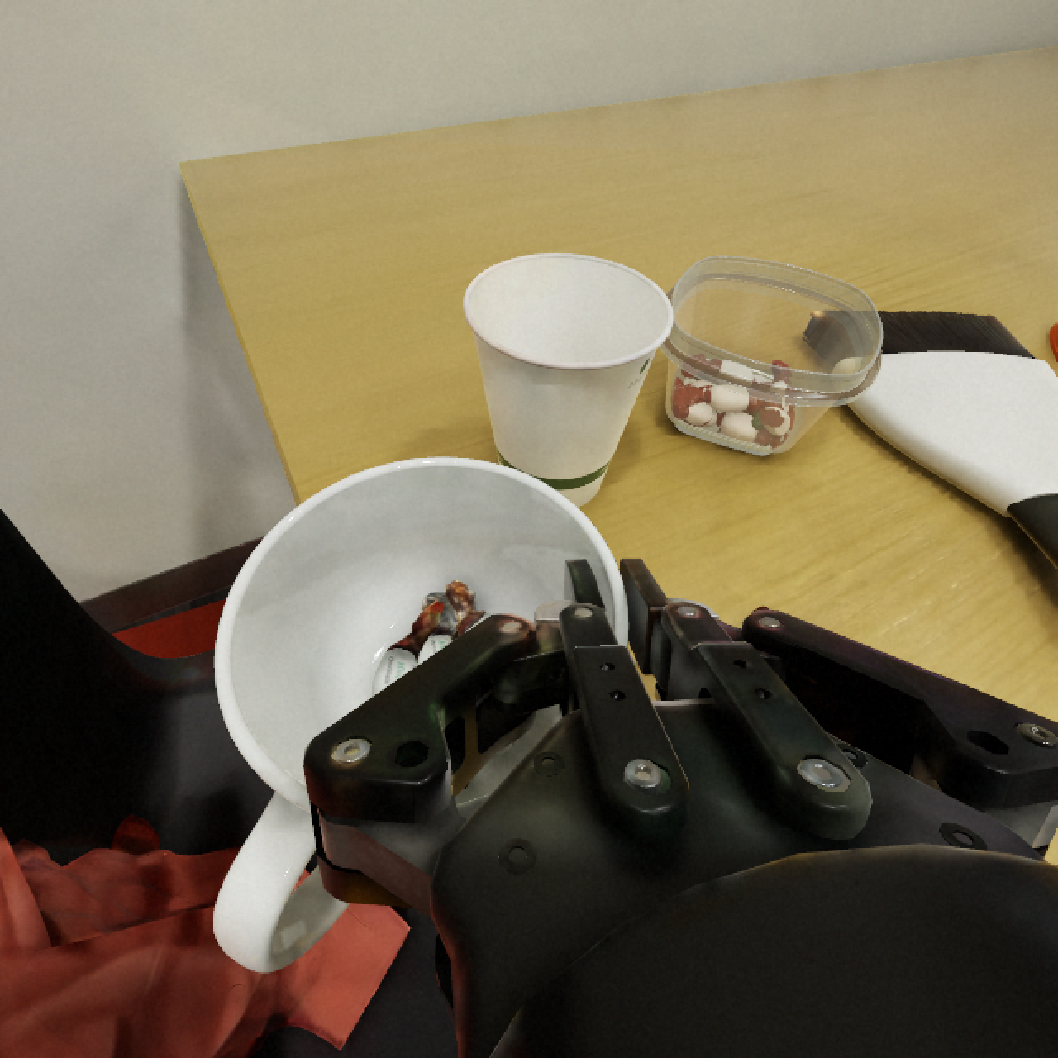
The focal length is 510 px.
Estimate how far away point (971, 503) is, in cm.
30.3
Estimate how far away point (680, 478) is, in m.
0.31
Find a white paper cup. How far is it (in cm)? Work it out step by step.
Position in the image: (581, 389)
Opposite edges: (469, 326), (635, 401)
Span in the image = sqrt((635 - 469)^2 + (401 - 326)^2) = 182 px
Physical span: about 7.9 cm
Distance = focal length * physical span / span in the image = 510 * 7.9 / 182 = 22.1 cm
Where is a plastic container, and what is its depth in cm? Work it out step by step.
Position in the image: (800, 323)
Opposite edges: (758, 454), (782, 263)
Span in the image = sqrt((782 - 758)^2 + (454 - 263)^2) = 193 px
Physical span: about 12.1 cm
Distance = focal length * physical span / span in the image = 510 * 12.1 / 193 = 32.0 cm
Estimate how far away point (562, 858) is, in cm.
6.6
